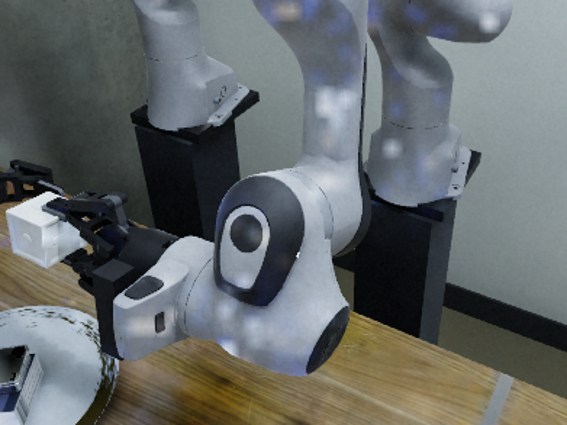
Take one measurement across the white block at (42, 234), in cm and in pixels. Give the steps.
Physical size ~ 7.3 cm
Endpoints: (24, 202), (59, 262)
Size in pixels = sqrt((59 - 24)**2 + (262 - 202)**2) = 69 px
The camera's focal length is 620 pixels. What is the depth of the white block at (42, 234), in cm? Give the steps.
Distance from the camera = focal length * physical size / size in pixels = 620 * 7.3 / 69 = 65.6 cm
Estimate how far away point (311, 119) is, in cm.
62.6
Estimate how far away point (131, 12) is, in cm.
173.1
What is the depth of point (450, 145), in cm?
101.9
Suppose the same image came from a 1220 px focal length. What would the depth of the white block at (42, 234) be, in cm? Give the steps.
Distance from the camera = focal length * physical size / size in pixels = 1220 * 7.3 / 69 = 129.1 cm
